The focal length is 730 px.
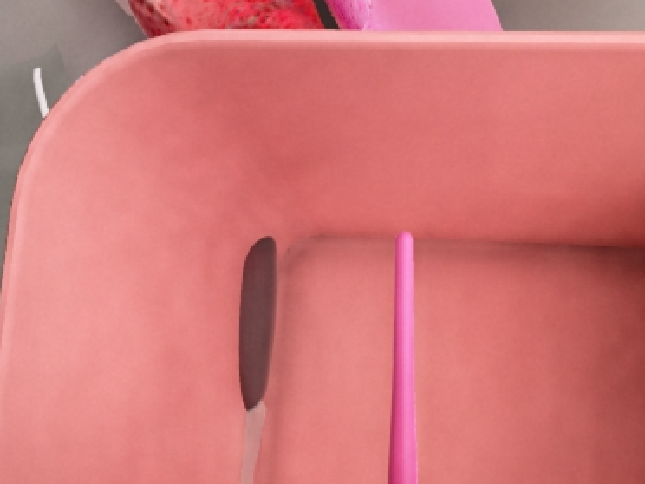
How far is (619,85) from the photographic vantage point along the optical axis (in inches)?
4.06

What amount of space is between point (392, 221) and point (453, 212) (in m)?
0.018

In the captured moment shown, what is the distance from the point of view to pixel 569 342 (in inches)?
7.51

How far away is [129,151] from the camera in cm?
12.2

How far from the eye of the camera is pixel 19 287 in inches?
4.10

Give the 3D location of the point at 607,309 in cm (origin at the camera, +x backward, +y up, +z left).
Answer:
(-19.0, -1.8, -7.5)

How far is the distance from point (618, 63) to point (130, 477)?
107mm

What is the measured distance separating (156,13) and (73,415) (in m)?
0.129

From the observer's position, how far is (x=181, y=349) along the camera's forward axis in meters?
0.152

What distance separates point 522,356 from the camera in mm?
192

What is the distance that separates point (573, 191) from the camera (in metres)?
0.150

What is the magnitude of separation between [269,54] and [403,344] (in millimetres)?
49

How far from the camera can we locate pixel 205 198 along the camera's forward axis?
15.2 centimetres

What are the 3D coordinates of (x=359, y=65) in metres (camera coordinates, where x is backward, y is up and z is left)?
(-0.104, 0.025, -0.005)

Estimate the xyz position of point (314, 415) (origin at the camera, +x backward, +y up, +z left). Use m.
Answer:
(-0.200, -0.047, 0.002)

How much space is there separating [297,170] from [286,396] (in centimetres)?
7.6

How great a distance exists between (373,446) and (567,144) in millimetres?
104

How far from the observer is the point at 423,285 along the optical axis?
199 millimetres
